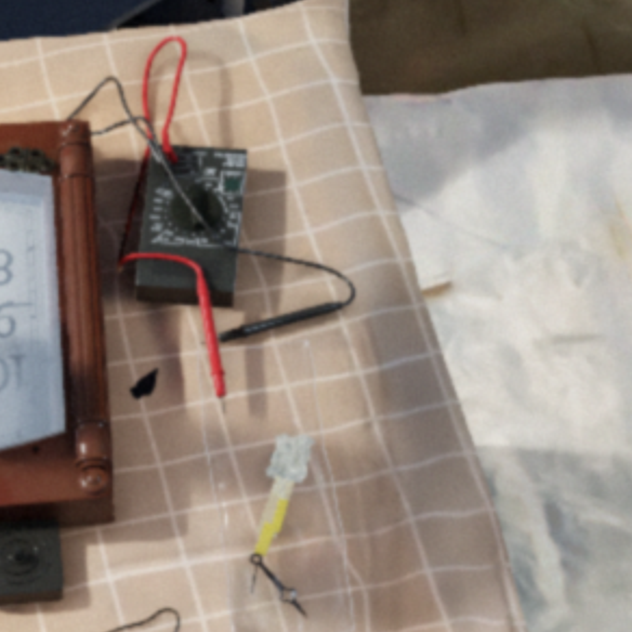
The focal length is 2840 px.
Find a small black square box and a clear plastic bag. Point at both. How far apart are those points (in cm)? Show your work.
Small black square box: at (27, 546), depth ≈ 187.2 cm
Clear plastic bag: at (291, 540), depth ≈ 186.9 cm
Offset across the image ≈ 17.4 cm
Depth offset = 187.2 - 186.9 = 0.3 cm
Straight-line distance = sqrt(offset across the image^2 + depth offset^2) = sqrt(17.4^2 + 0.3^2) = 17.4 cm
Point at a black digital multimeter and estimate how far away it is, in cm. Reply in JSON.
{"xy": [161, 232], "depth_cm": 200.5}
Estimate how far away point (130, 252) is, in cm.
202.5
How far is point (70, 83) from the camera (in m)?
2.117
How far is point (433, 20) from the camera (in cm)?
285.9
